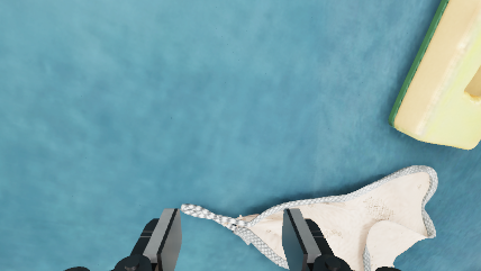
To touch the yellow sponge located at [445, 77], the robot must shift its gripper 147 mm right, 66 mm up and 84 mm forward.
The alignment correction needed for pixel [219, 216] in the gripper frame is 9 mm left and 37 mm down.
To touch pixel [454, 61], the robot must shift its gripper 149 mm right, 76 mm up and 84 mm forward.
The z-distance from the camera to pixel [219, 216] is 216 mm.
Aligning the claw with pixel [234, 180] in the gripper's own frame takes 2 mm right and 10 mm down.
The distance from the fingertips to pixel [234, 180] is 82 mm.
